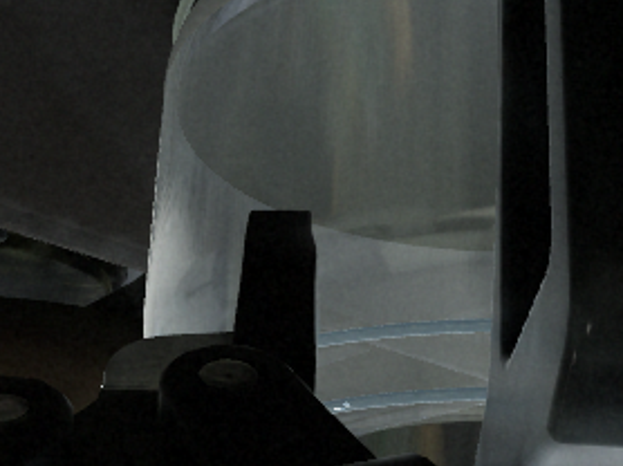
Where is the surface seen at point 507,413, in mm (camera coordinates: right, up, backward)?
(22, -21, -174)

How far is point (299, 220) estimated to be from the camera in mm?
161

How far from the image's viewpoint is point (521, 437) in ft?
0.54

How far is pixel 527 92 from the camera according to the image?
191mm

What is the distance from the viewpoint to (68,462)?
0.12 meters

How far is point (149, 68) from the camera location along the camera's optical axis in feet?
0.96

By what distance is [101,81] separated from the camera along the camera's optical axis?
299 mm

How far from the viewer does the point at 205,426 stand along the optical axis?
11.5 centimetres

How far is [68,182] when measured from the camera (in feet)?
1.14

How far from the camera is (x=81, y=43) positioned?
284 millimetres
